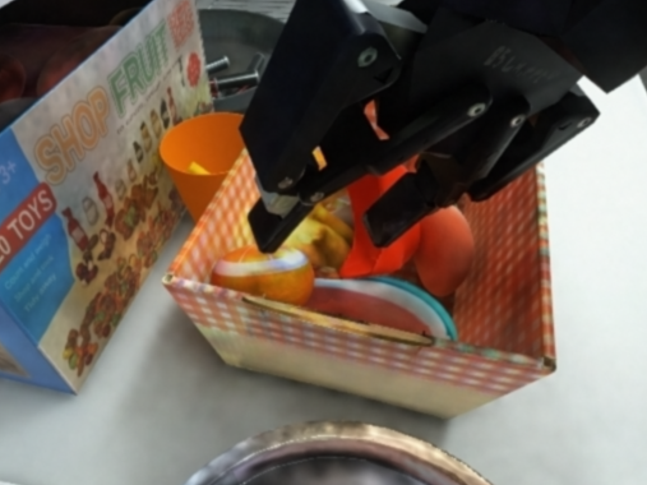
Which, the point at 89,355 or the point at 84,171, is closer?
the point at 84,171

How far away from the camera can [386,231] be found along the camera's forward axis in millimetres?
243

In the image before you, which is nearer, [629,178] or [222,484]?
[222,484]

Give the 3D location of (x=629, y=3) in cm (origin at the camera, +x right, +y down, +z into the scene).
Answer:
(6.8, -5.3, 12.0)

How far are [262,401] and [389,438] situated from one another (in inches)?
7.62

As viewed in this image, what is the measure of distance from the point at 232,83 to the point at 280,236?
0.379 meters

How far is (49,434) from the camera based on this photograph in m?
0.253

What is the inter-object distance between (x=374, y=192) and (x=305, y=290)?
0.364ft

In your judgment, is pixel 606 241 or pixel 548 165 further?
pixel 548 165

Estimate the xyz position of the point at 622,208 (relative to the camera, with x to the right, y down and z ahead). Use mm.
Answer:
(239, -24, 413)

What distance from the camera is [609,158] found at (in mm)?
462

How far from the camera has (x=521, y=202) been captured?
0.283m

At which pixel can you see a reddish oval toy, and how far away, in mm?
[451, 245], 305 mm

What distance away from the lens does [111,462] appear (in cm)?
24.3

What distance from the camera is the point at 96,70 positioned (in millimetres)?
256

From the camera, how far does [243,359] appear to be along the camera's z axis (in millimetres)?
276

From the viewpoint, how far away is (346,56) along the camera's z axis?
11.8 cm

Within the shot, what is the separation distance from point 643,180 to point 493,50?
370 millimetres
